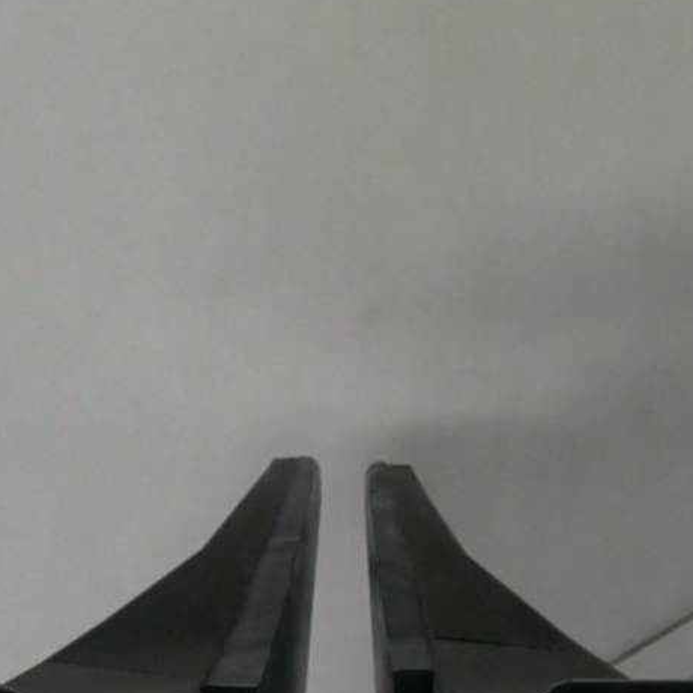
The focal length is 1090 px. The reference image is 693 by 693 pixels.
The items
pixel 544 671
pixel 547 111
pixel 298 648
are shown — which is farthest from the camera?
pixel 547 111

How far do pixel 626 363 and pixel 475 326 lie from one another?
26 millimetres

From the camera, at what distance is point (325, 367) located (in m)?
0.18

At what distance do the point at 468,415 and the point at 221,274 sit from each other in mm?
48

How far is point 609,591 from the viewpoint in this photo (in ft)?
0.64

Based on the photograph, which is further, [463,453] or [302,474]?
[463,453]

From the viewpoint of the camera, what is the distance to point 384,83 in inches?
6.72

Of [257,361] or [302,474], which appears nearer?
[302,474]

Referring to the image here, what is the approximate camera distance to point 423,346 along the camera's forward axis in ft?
0.60

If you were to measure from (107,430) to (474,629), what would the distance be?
4.33 inches

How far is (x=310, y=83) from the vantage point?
17.1 cm

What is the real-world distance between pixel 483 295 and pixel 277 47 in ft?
0.17

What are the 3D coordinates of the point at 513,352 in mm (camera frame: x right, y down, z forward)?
(28, 1, 183)

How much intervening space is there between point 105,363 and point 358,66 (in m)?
0.06

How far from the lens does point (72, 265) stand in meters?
0.18

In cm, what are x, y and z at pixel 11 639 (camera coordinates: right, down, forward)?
(-6.0, 5.3, 19.9)

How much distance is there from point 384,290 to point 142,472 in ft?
0.17

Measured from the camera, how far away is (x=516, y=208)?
176 mm

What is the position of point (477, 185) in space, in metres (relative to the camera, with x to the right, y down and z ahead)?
(0.021, -0.026, 0.175)

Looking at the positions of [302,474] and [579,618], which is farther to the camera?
[579,618]

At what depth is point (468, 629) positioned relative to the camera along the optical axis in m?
0.09

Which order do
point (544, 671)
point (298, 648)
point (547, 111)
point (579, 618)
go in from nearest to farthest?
point (544, 671) < point (298, 648) < point (547, 111) < point (579, 618)

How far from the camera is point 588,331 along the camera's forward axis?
0.18 m
